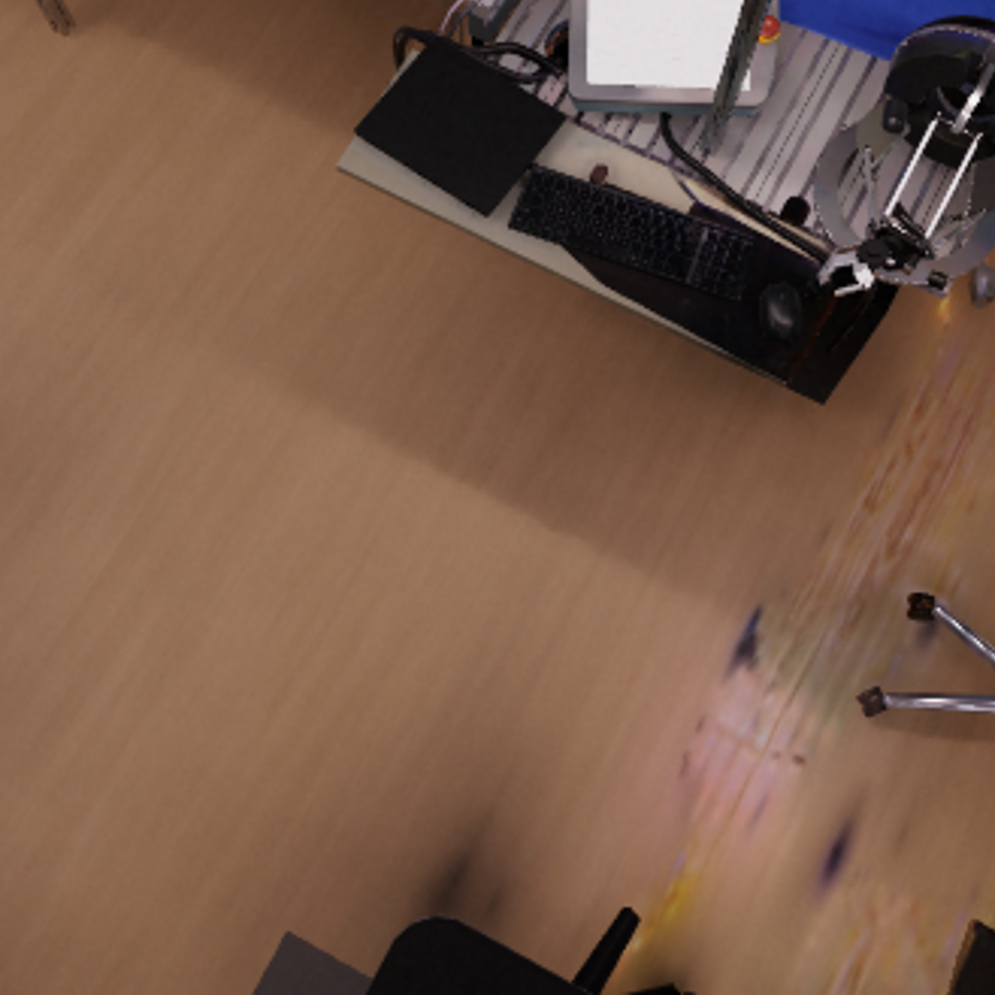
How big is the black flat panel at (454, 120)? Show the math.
True span ≈ 25.2 cm
Endpoints: (393, 82), (528, 167)
Span in the image = sqrt((528 - 393)^2 + (167 - 82)^2) = 160 px
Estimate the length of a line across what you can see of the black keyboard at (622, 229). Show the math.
True span ≈ 35.6 cm
Endpoints: (520, 195), (749, 272)
Span in the image = sqrt((749 - 520)^2 + (272 - 195)^2) = 242 px
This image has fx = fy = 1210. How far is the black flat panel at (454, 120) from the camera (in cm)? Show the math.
Distance = focal length * true span / span in the image = 1210 * 25.2 / 160 = 190.6 cm
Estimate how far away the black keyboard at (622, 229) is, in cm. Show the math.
Distance = focal length * true span / span in the image = 1210 * 35.6 / 242 = 178.0 cm
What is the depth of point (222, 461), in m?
2.458
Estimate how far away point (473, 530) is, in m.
2.429
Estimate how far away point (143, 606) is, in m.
2.363
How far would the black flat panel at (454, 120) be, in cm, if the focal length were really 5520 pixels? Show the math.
Distance = focal length * true span / span in the image = 5520 * 25.2 / 160 = 869.4 cm
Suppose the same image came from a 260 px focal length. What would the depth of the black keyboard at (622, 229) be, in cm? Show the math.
Distance = focal length * true span / span in the image = 260 * 35.6 / 242 = 38.2 cm
